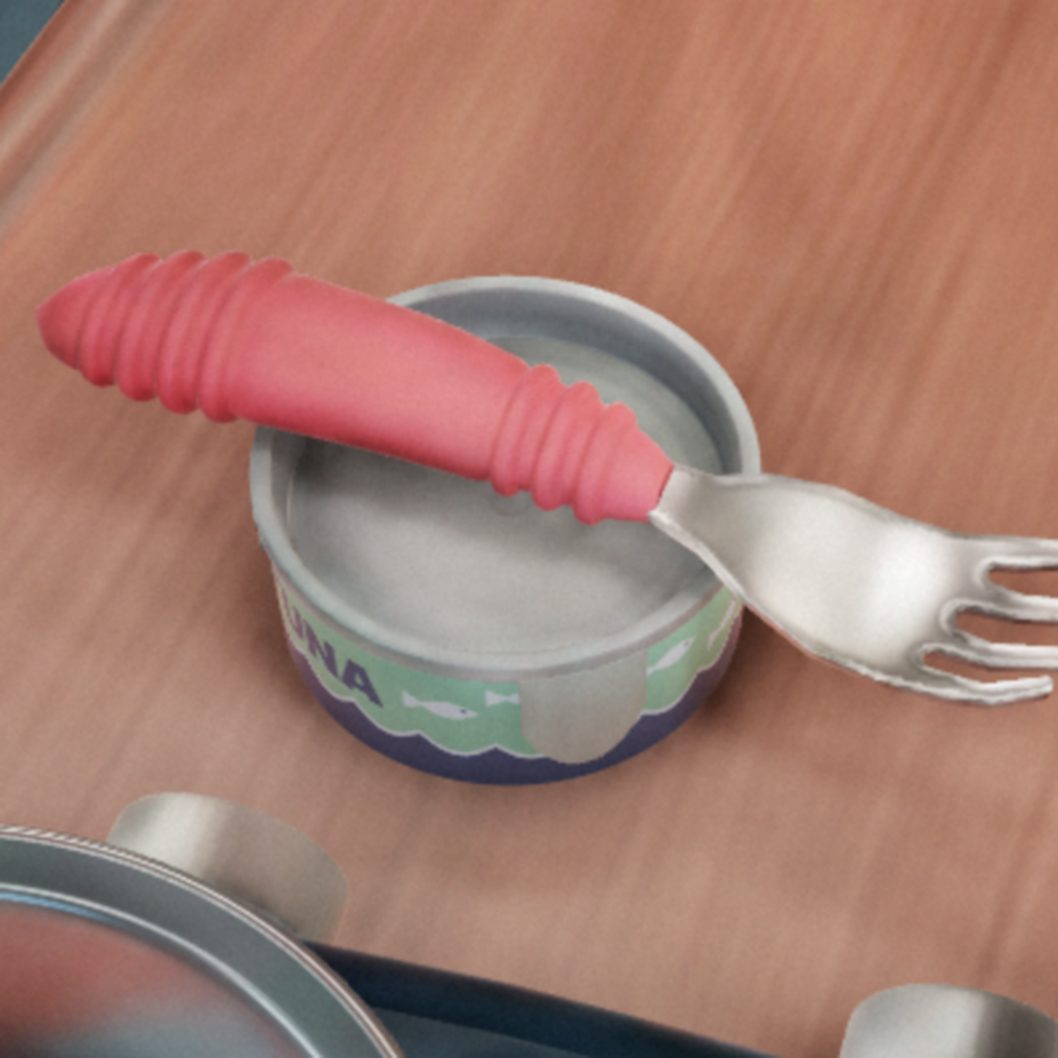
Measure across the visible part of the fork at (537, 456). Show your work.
Physical size ≈ 12.5 cm
Edge pixels: (61, 287), (998, 621)
Size in the image = sqrt((998 - 61)^2 + (621 - 287)^2) = 995 px
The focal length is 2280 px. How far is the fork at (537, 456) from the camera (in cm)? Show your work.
Depth = focal length * physical size / size in the image = 2280 * 12.5 / 995 = 28.6 cm
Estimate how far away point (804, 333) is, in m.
0.354
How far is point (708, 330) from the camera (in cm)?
35.3
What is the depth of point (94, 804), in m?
0.297
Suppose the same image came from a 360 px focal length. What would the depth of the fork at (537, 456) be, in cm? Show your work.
Depth = focal length * physical size / size in the image = 360 * 12.5 / 995 = 4.5 cm
